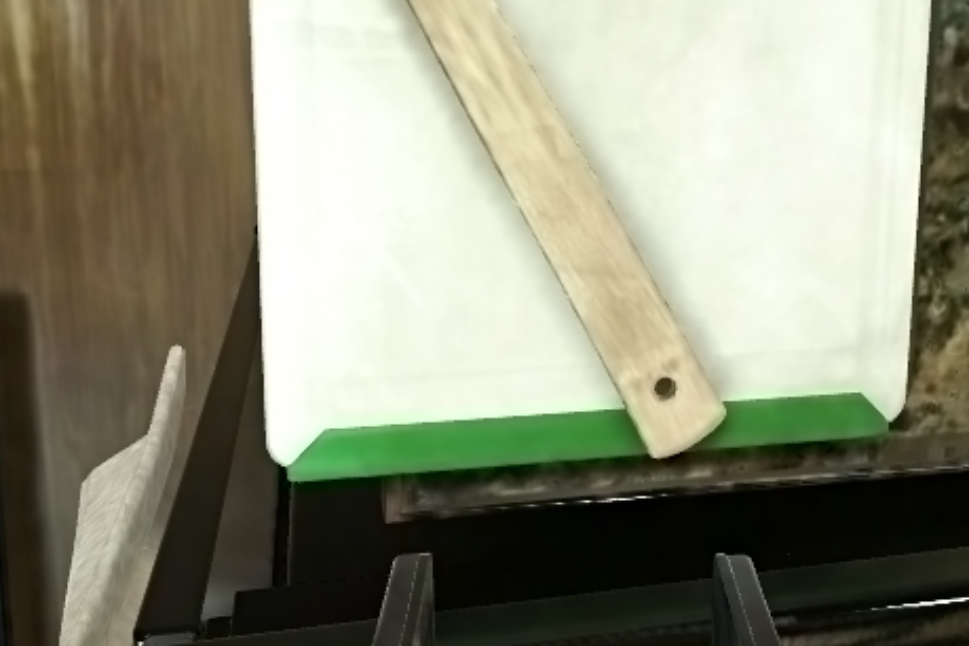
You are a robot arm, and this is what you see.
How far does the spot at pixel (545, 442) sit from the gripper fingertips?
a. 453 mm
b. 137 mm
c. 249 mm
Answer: b
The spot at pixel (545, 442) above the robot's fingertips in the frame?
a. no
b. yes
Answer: b
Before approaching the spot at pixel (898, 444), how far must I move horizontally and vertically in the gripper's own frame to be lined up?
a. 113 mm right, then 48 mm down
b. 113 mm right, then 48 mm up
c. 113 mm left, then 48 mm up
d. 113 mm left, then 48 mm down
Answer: a
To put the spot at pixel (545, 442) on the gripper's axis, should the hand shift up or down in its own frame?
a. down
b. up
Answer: a
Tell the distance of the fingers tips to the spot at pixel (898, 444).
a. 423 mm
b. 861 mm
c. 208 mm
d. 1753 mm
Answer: c
